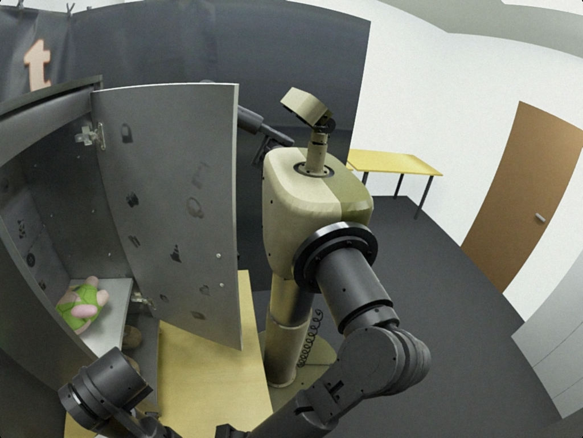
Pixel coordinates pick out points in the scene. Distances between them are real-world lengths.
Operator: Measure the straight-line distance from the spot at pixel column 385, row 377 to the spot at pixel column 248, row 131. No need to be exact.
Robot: 0.82 m.
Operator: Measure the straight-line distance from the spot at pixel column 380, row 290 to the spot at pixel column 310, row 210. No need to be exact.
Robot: 0.17 m.
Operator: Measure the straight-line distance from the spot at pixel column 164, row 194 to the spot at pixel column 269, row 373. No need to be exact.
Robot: 0.98 m.
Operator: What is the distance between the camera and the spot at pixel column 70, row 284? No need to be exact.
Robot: 0.60 m.
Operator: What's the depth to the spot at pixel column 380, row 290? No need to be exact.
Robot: 0.34 m.
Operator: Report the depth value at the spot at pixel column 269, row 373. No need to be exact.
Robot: 1.03 m.
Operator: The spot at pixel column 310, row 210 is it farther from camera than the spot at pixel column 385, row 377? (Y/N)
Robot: Y.
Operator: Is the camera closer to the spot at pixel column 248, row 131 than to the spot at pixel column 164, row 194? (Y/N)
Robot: N.
